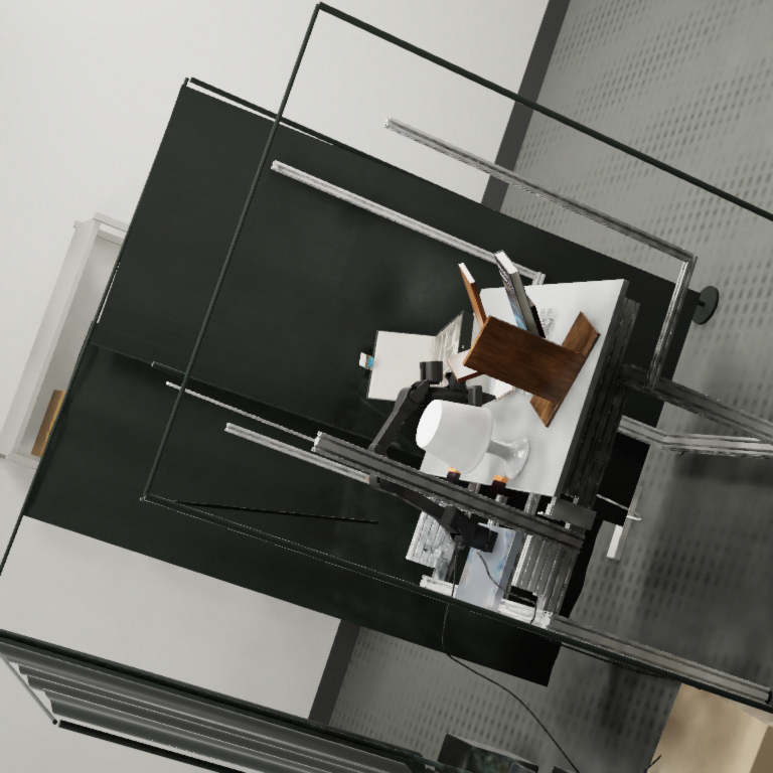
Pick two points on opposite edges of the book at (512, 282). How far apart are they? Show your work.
Physical span ≈ 23.2 cm
Edges: (502, 250), (529, 331)
Apparent span = √((529 - 502)² + (331 - 250)²) = 85 px
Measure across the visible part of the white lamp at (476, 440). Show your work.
Physical span ≈ 31.6 cm
Edges: (416, 430), (530, 450)
Apparent span = √((530 - 416)² + (450 - 430)²) = 116 px
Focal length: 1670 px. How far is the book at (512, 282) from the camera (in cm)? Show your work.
Depth = focal length × physical span / apparent span = 1670 × 23.2 / 85 = 455.8 cm
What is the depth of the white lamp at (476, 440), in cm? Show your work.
Depth = focal length × physical span / apparent span = 1670 × 31.6 / 116 = 454.9 cm
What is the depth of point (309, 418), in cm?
519.2
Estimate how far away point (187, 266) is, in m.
5.044
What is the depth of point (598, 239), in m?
6.668
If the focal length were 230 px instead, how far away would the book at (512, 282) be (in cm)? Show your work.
Depth = focal length × physical span / apparent span = 230 × 23.2 / 85 = 62.8 cm
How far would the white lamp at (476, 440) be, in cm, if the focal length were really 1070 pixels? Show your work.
Depth = focal length × physical span / apparent span = 1070 × 31.6 / 116 = 291.5 cm
